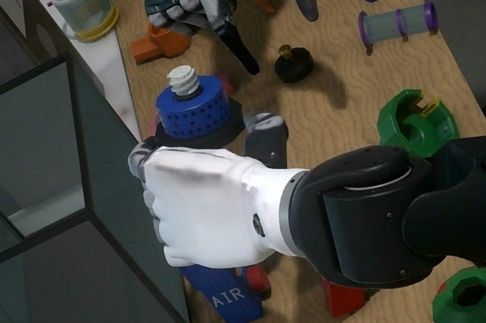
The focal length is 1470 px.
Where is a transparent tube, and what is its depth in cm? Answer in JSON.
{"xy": [427, 15], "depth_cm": 122.8}
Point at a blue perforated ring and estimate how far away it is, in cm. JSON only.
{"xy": [190, 117], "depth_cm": 101.5}
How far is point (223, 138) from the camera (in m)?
1.021
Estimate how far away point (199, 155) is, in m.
0.951
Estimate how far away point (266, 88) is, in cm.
129.4
